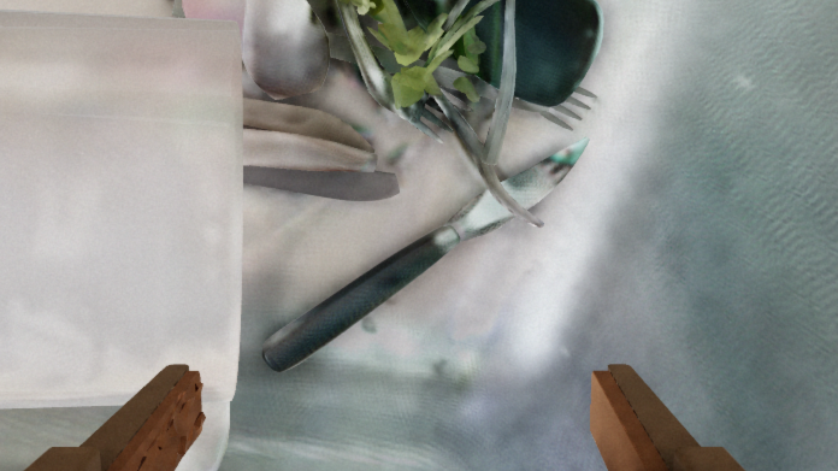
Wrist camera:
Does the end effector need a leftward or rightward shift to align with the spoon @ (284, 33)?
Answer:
Left
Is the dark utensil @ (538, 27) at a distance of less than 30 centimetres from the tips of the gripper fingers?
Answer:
Yep
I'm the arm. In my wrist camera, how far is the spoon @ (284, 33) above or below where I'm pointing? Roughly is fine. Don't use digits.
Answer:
Up by eight centimetres
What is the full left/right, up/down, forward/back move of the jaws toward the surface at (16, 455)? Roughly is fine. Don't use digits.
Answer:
Left by fifteen centimetres, down by eight centimetres and forward by twelve centimetres
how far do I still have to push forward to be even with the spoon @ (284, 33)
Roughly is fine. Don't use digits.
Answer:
Fifteen centimetres
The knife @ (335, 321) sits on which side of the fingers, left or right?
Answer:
Left
